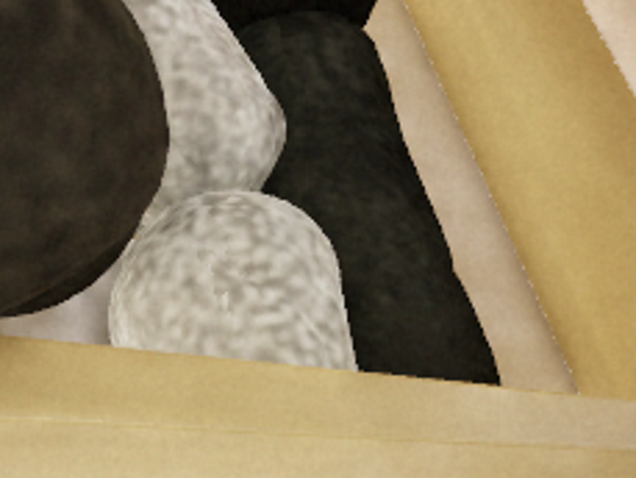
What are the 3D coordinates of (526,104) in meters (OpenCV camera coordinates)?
(0.082, -0.055, 0.466)

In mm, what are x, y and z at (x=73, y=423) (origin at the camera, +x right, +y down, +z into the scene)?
(-34, 26, 153)

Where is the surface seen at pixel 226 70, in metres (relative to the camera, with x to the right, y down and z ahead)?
(-0.025, -0.046, 0.305)

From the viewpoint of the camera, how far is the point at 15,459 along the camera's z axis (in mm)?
159

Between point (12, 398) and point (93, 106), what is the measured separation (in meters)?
0.046

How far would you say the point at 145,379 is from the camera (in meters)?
0.165

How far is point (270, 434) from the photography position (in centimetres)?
18.1

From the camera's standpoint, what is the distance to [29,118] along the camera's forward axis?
11.5 centimetres

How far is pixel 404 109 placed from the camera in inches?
18.16

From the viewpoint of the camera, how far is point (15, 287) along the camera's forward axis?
125 millimetres

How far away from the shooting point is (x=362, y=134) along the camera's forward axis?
32.1 centimetres

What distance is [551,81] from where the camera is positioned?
45.9 centimetres

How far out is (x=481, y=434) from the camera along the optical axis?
0.220m
